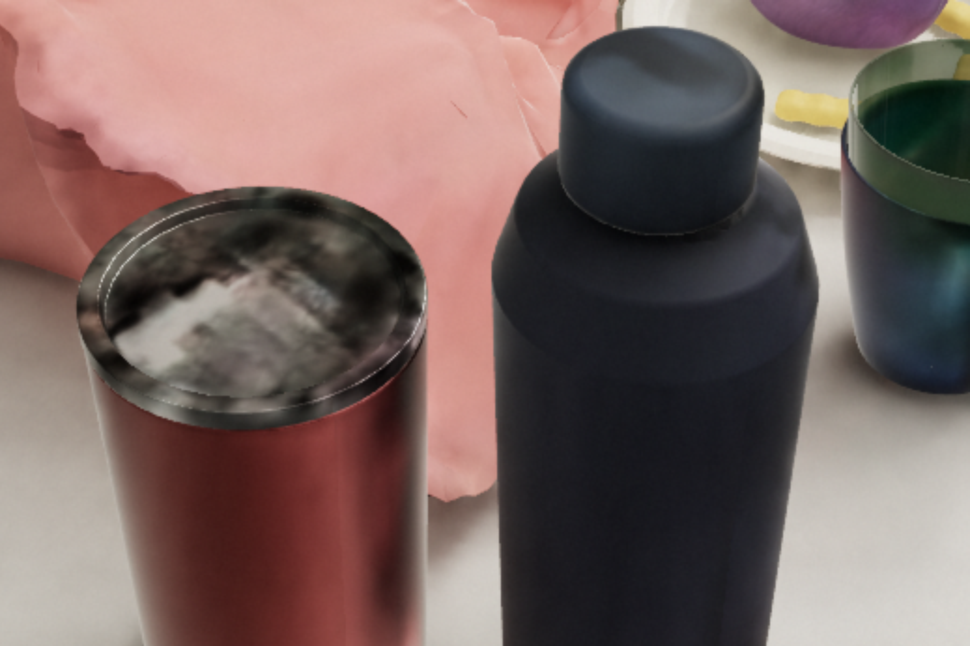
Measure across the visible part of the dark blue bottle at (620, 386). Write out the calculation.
Real size ≈ 7.0 cm
Endpoints: (495, 386), (805, 386)
Size in the image = 805 − 495 = 310 px
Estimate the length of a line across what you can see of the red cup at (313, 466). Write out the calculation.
Real size ≈ 7.9 cm
Endpoints: (108, 466), (427, 466)
Size in the image = 427 − 108 = 319 px
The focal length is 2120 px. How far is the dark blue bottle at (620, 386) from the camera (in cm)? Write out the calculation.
Distance from the camera = focal length × real size / size in the image = 2120 × 7.0 / 310 = 47.9 cm
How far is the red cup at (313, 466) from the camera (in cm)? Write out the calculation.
Distance from the camera = focal length × real size / size in the image = 2120 × 7.9 / 319 = 52.5 cm
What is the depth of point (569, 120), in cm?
44.0
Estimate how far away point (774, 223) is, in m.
0.455
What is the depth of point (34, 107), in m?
0.628
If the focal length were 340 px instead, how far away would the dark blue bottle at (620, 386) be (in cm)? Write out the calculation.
Distance from the camera = focal length × real size / size in the image = 340 × 7.0 / 310 = 7.7 cm
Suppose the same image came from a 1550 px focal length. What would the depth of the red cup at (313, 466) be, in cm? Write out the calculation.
Distance from the camera = focal length × real size / size in the image = 1550 × 7.9 / 319 = 38.4 cm
